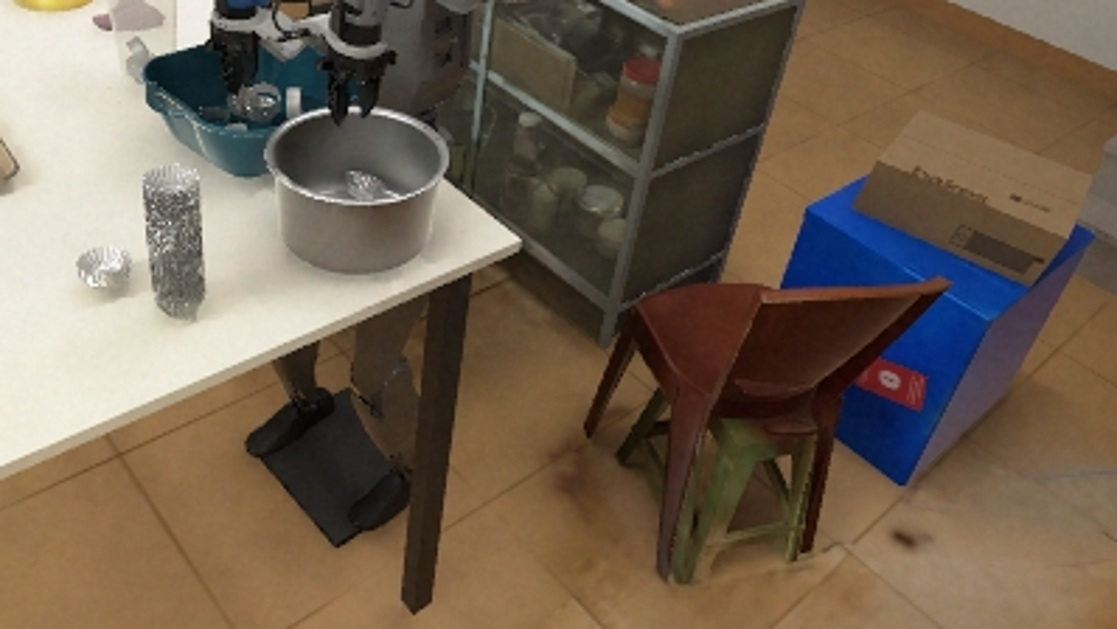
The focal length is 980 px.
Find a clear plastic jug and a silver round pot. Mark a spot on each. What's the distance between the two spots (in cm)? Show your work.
Clear plastic jug: pixel (144, 29), depth ≈ 136.5 cm
Silver round pot: pixel (298, 167), depth ≈ 123.4 cm
Gap in the image plane ≈ 31.5 cm
Depth gap = 136.5 − 123.4 = 13.1 cm
Total distance = √(gap in the image plane² + depth gap²) = √(31.5² + 13.1²) = 34.1 cm
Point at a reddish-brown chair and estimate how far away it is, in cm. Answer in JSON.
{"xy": [790, 358], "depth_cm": 156.9}
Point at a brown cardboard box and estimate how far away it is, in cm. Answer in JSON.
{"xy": [980, 212], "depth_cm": 189.1}
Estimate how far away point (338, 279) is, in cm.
114.7
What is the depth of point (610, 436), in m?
2.08
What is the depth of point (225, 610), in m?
1.65
